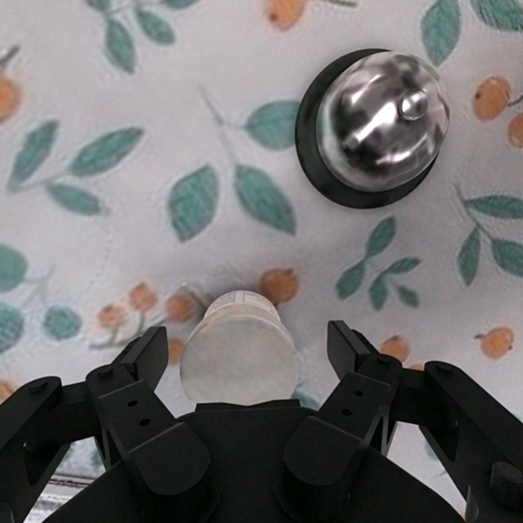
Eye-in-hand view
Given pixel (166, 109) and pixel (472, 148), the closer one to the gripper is pixel (166, 109).
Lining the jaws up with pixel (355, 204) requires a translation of 6.3 cm right and 7.0 cm up.
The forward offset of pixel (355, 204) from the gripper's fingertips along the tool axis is 2.2 cm.
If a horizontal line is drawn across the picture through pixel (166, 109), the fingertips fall below it.
